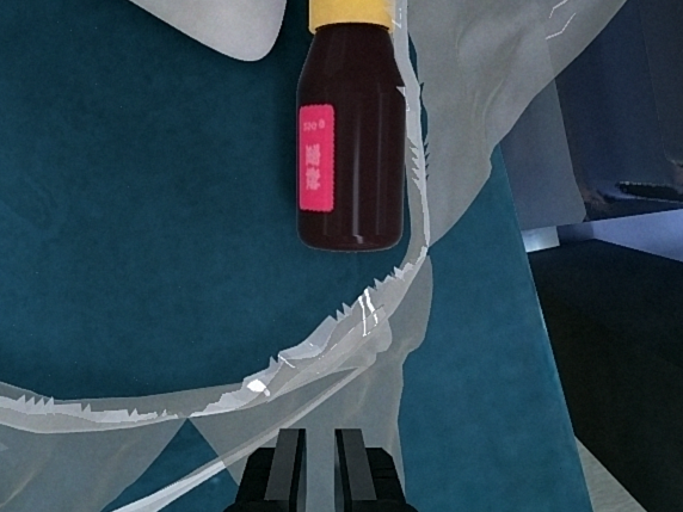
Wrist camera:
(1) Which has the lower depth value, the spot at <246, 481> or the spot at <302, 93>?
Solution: The spot at <246, 481>.
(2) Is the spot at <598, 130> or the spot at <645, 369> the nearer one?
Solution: The spot at <645, 369>.
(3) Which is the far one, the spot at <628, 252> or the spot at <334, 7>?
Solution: The spot at <628, 252>.
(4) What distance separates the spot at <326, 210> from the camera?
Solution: 30.1 cm.
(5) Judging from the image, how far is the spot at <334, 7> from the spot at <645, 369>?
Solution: 31.8 cm.
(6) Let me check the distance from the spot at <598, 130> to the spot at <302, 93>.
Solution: 32.4 cm.
